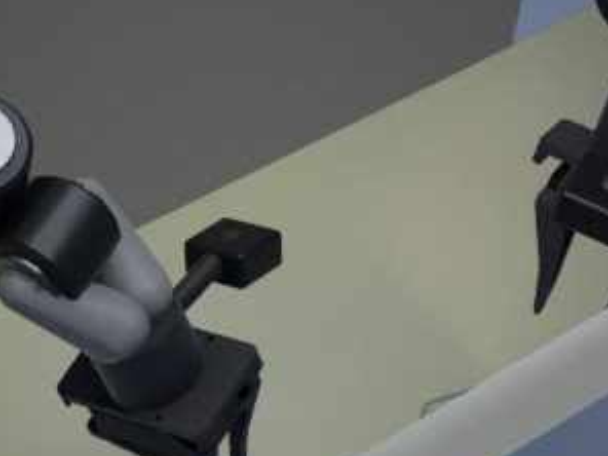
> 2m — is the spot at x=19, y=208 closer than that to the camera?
yes
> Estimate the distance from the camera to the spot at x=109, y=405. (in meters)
1.24
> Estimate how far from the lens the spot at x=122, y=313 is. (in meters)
1.19
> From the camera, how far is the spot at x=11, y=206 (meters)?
1.17
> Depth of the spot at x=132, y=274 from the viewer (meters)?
1.20
